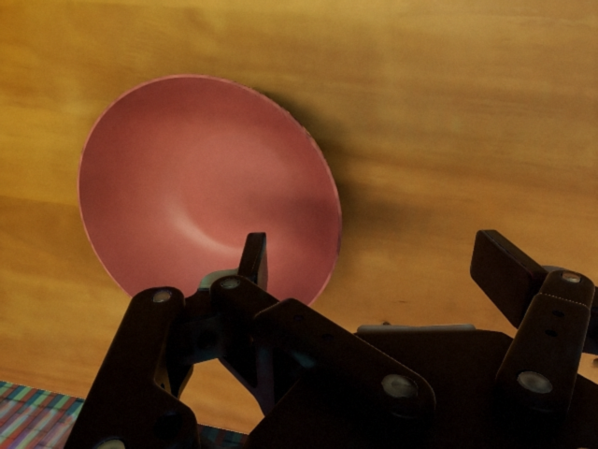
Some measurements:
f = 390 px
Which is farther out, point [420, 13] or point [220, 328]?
Point [420, 13]
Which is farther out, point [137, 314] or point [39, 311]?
Point [39, 311]
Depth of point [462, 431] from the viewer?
69 mm
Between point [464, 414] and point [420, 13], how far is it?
232 mm
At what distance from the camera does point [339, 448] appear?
66 mm
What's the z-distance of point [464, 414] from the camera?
72 mm
